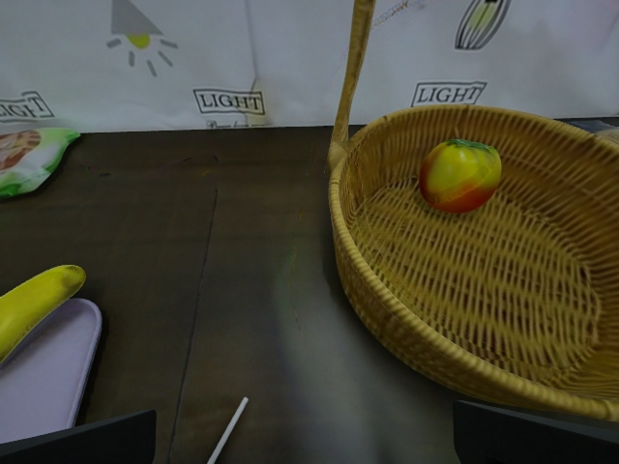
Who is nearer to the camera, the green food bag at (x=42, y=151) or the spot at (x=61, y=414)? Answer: The spot at (x=61, y=414)
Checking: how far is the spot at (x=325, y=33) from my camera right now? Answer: 0.295 meters
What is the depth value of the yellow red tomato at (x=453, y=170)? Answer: 0.238 meters
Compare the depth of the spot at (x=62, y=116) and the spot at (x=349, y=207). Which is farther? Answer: The spot at (x=62, y=116)
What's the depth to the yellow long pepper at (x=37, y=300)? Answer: 0.199 meters
